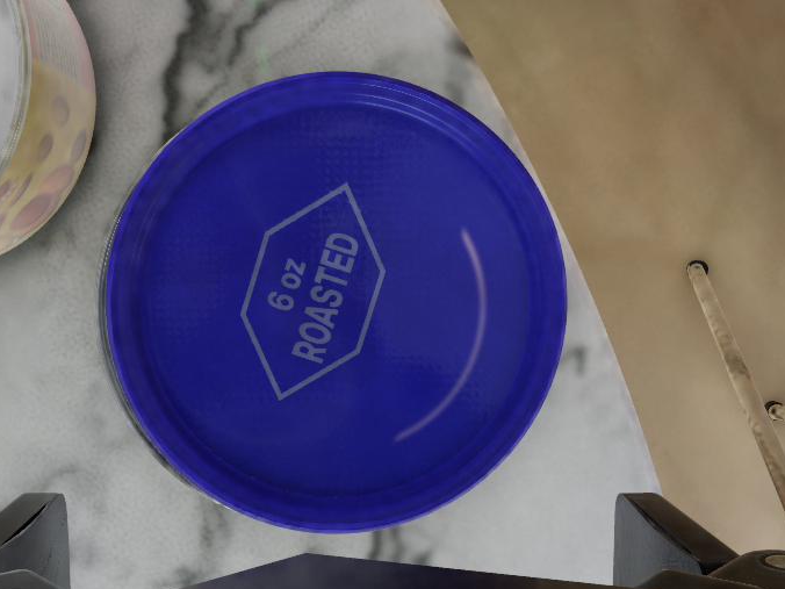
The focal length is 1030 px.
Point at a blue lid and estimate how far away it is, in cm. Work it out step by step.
Location: (322, 346)
Edge pixels: (172, 465), (499, 138)
Apparent size = sqrt((499 - 172)^2 + (465 - 138)^2) = 462 px
Physical size: about 8.6 cm
Distance = focal length * physical size / apparent size = 1030 * 8.6 / 462 = 19.2 cm
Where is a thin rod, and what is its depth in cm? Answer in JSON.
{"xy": [750, 402], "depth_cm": 76.5}
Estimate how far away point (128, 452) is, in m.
0.262
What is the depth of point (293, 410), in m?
0.196
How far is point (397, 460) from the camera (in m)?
0.197
